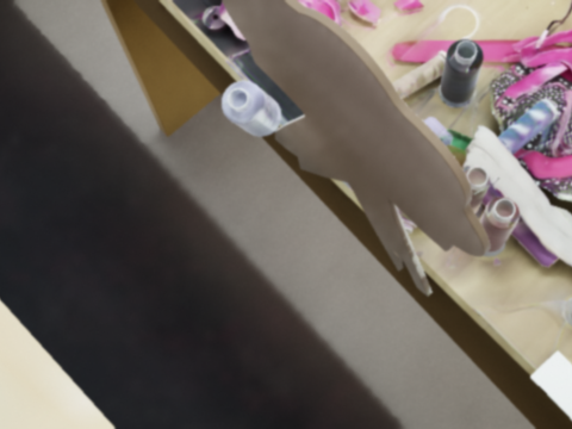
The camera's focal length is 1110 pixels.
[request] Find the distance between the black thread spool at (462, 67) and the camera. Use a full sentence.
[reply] In camera coordinates, the black thread spool at (462, 67) has a depth of 0.63 metres.
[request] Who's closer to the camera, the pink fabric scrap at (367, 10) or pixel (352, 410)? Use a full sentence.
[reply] Looking at the pink fabric scrap at (367, 10) and pixel (352, 410), what sits nearer the lens is the pink fabric scrap at (367, 10).
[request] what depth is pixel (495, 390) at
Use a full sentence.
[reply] The range from the camera to pixel (495, 390) is 1.36 metres.
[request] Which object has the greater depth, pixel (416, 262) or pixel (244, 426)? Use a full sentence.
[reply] Of pixel (416, 262) and pixel (244, 426), the one sitting further away is pixel (244, 426).
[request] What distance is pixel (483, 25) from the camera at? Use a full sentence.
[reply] From the viewpoint of this photo, pixel (483, 25) is 0.69 metres away.
